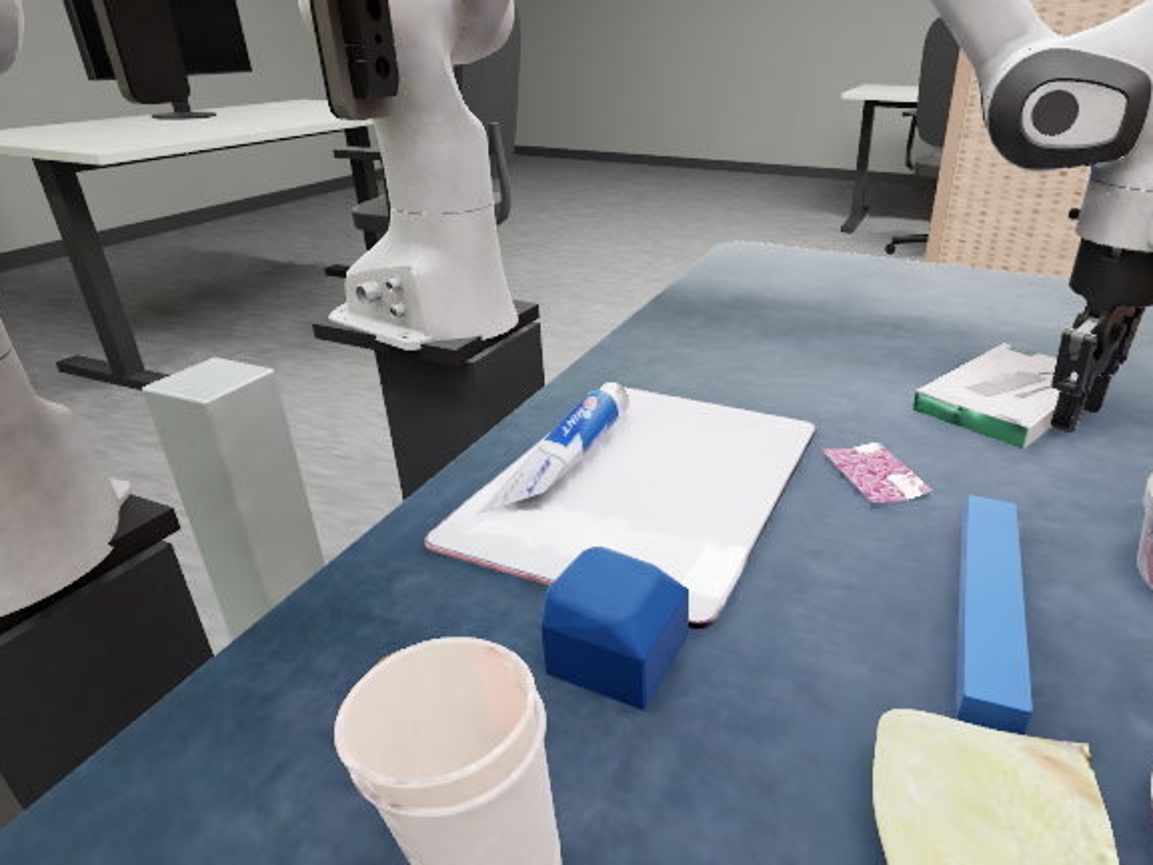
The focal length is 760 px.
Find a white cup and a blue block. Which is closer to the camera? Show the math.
White cup: at (423, 699), depth ≈ 31.9 cm
Blue block: at (623, 655), depth ≈ 40.0 cm
Comparison: 31.9 < 40.0
Closer to the camera: white cup
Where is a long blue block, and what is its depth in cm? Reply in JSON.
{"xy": [989, 521], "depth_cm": 53.7}
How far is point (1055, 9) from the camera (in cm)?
131.6
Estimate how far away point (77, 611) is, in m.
0.49
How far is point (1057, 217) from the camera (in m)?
1.42
